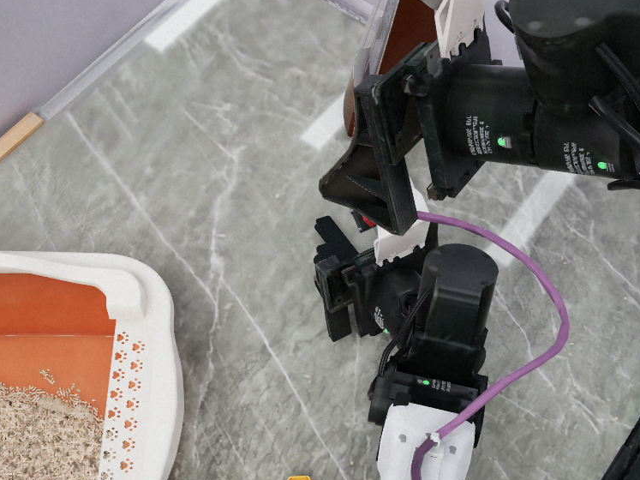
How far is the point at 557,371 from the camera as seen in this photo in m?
0.813

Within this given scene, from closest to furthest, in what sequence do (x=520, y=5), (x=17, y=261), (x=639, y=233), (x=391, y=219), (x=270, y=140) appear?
1. (x=520, y=5)
2. (x=391, y=219)
3. (x=17, y=261)
4. (x=639, y=233)
5. (x=270, y=140)

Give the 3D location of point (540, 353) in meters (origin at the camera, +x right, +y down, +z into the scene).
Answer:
(0.219, 0.113, 0.823)

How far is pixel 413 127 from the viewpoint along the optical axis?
1.627 feet

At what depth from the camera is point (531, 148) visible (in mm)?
469

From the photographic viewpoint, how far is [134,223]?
906 millimetres

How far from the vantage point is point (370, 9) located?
1101mm

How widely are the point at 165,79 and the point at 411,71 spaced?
593 millimetres

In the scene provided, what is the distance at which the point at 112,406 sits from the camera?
68.4cm

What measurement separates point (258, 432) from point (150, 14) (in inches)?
22.87

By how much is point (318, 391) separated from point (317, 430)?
39mm

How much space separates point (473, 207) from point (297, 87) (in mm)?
260

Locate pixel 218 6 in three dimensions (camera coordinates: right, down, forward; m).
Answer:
(-0.130, -0.298, 1.068)

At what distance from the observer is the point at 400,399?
0.606 meters

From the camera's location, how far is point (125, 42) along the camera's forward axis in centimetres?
105.7

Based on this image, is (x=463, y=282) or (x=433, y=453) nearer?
(x=433, y=453)

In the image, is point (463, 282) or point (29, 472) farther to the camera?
point (29, 472)

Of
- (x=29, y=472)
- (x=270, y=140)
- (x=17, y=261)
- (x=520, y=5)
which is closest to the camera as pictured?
(x=520, y=5)

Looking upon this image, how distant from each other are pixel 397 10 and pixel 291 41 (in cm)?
24.6

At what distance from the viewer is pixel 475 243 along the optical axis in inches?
34.95

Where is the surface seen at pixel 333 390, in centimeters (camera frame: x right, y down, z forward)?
(1.3, 14.6, 80.6)

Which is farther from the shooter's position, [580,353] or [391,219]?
[580,353]

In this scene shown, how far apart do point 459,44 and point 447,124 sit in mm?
49
